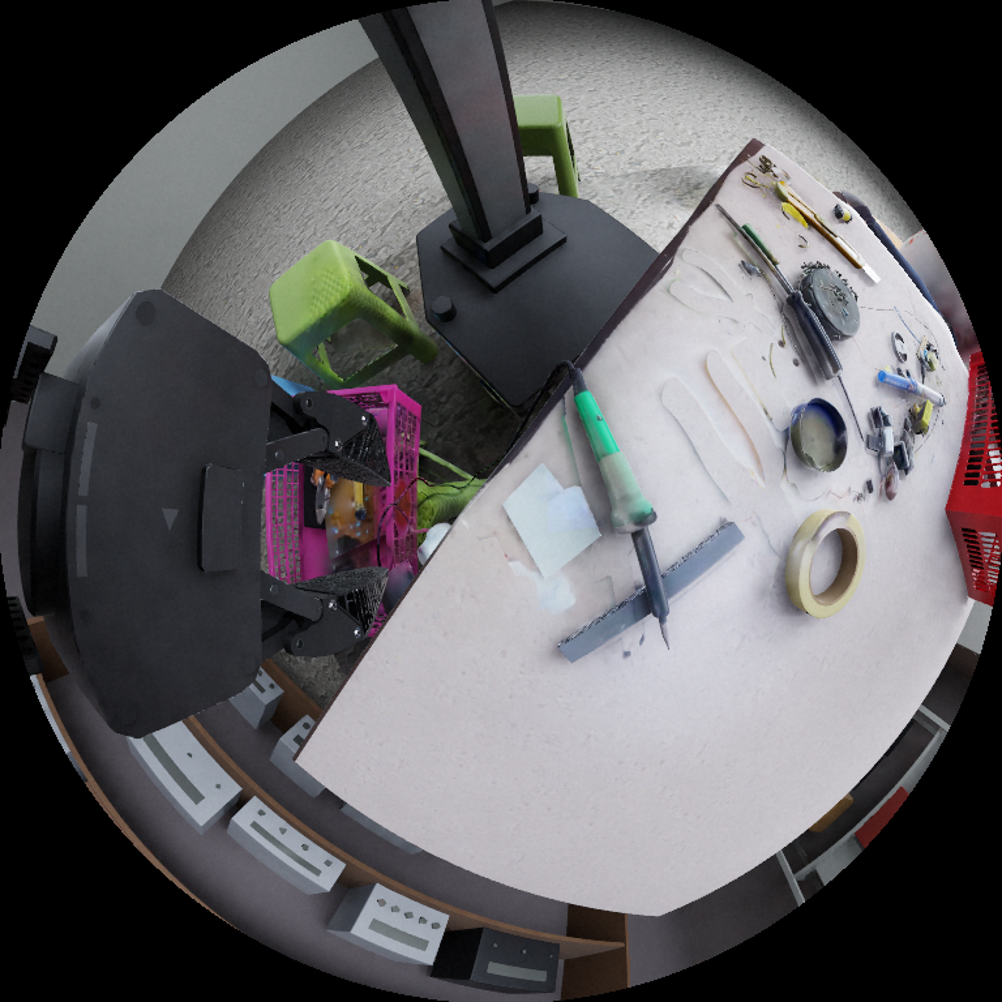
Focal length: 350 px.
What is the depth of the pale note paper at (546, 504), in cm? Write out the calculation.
Physical span ≈ 7.0 cm
Endpoints: (529, 475), (575, 555)
Apparent span = √((575 − 529)² + (555 − 475)²) = 92 px
Depth = focal length × physical span / apparent span = 350 × 7.0 / 92 = 26.6 cm
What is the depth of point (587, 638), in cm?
24.8
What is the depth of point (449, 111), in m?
0.266
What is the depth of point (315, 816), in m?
0.839
